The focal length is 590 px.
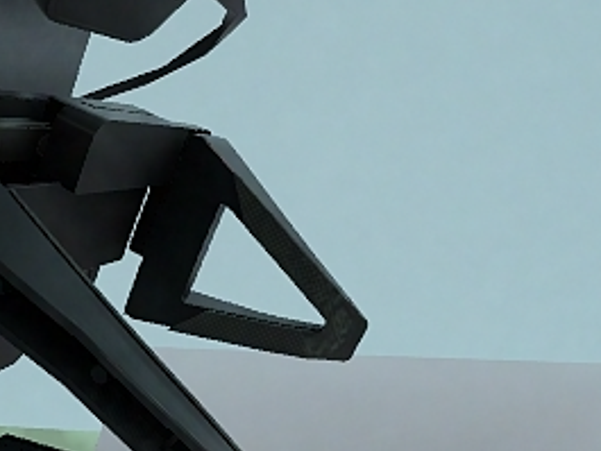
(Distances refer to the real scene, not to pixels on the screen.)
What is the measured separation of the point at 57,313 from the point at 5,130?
0.07 m

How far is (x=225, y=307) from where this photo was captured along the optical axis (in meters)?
0.19

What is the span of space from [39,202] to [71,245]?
1.02 inches

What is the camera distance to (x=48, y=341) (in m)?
0.08

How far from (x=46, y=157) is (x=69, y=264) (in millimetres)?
68

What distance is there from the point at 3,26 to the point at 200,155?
0.247 ft

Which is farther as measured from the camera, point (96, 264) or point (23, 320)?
point (96, 264)

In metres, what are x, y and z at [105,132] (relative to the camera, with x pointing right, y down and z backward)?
(-0.047, -0.024, -0.139)

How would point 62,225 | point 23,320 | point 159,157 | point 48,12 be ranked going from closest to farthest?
point 23,320 → point 48,12 → point 62,225 → point 159,157

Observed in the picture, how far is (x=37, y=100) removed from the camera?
0.447 feet

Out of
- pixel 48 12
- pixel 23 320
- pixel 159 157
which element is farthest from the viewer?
pixel 159 157

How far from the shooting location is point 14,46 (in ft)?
0.43

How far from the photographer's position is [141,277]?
0.19 m

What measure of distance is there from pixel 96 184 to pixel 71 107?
2.1cm

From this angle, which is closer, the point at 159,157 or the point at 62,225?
the point at 62,225

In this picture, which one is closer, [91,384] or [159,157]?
[91,384]

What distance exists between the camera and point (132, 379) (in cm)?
7.4

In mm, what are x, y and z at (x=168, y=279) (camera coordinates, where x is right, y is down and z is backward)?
(-43, 17, -190)

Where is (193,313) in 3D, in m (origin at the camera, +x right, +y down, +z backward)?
(-0.034, 0.028, -0.188)

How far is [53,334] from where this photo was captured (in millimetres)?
79

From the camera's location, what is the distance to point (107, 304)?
0.08 m

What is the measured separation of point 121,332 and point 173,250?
0.11 metres

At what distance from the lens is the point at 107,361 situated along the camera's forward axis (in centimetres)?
7.4
